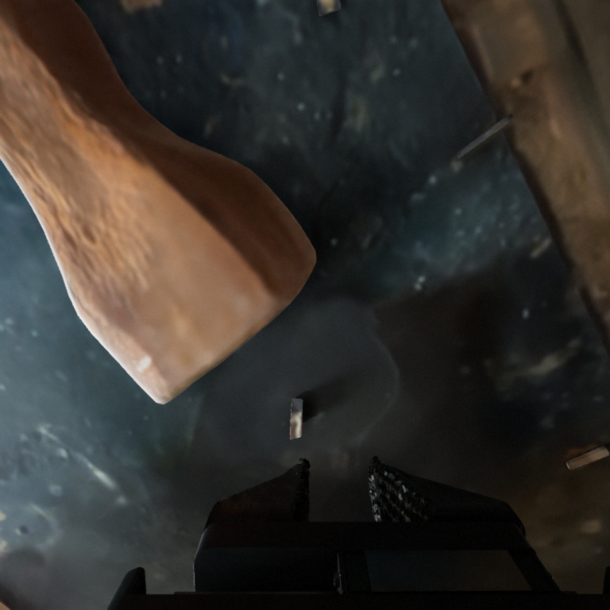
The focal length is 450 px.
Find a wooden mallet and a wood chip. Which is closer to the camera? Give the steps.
Wooden mallet: pixel (167, 314), depth ≈ 15.7 cm
Wood chip: pixel (573, 465), depth ≈ 25.4 cm
Depths: 15.7 < 25.4
Closer: wooden mallet
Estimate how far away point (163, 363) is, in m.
0.164
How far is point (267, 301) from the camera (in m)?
0.149
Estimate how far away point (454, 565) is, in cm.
8.8
